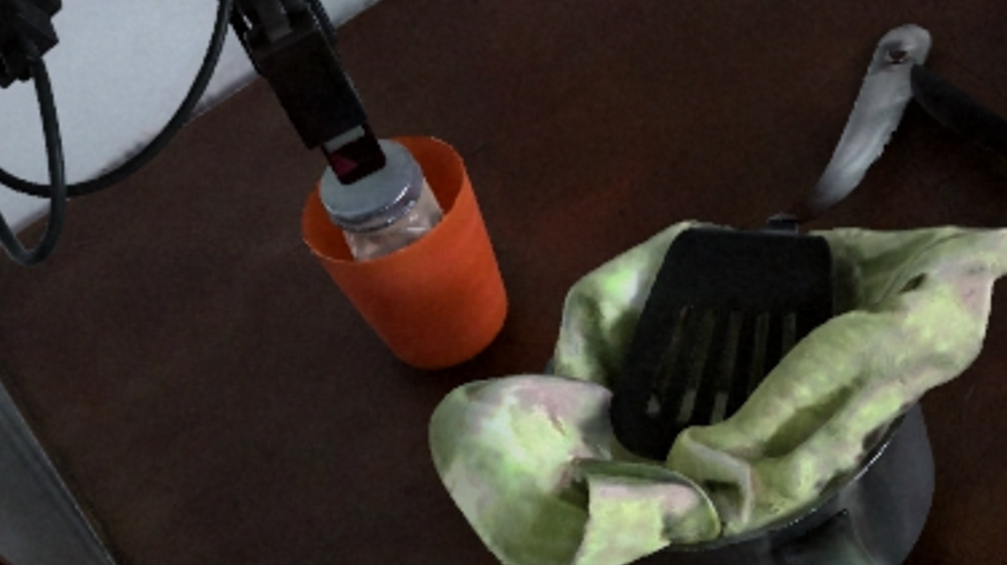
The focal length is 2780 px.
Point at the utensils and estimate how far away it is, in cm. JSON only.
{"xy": [933, 95], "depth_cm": 121.2}
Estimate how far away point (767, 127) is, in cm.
127.2
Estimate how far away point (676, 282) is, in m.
1.078
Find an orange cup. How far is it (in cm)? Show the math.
Position in the image: (445, 271)
Edge pixels: (346, 296), (481, 219)
Size in pixels = sqrt((481 - 346)^2 + (296 - 219)^2) = 155 px
True size ≈ 6.7 cm
Distance from the camera = focal length * true size / size in pixels = 2780 * 6.7 / 155 = 120.2 cm
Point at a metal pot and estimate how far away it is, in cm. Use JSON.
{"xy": [794, 555], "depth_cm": 99.9}
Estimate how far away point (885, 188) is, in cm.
121.7
